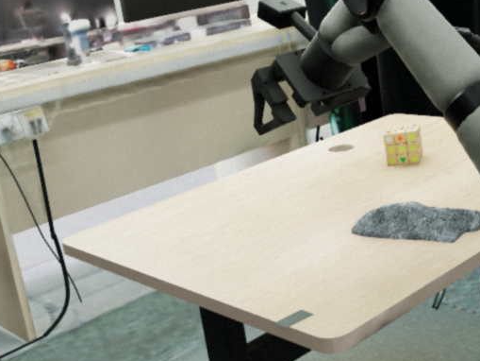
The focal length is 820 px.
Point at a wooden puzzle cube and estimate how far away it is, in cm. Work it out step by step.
Pixel: (401, 153)
Opposite edges: (401, 125), (404, 164)
Apparent size = sqrt((404 - 401)^2 + (164 - 125)^2) = 39 px
Real size: about 6.9 cm
Depth = focal length * real size / apparent size = 820 * 6.9 / 39 = 145.1 cm
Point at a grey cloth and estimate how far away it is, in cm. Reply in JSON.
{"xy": [441, 221], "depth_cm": 106.6}
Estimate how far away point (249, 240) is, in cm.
114.3
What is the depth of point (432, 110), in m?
2.87
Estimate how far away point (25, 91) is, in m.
2.42
